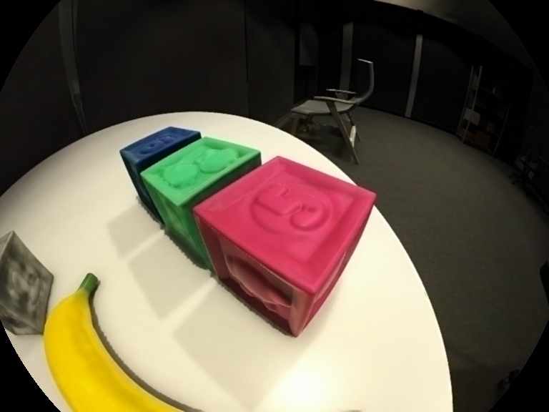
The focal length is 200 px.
quick q: pixel (352, 290) under 4 centimetres from the cam? True or false?
False

Depth to the armchair at (354, 104), please. I need it in centimetres.
Approximately 145.0 centimetres

What's nearer the camera in this picture, pixel (76, 109) or the yellow banana at (76, 312)?
The yellow banana at (76, 312)

Okay, the pink block at (294, 207) versus pixel (104, 278): which one's closer to the camera?
The pink block at (294, 207)

is pixel (149, 288) further away than 5 centimetres from cam
True or false?
True

Less than 7 centimetres from the camera: is that where pixel (156, 255) is? True or false?
False

How far does the pink block at (294, 207) sit from the yellow banana at (76, 312) (centimetres)?
Approximately 12.7 centimetres

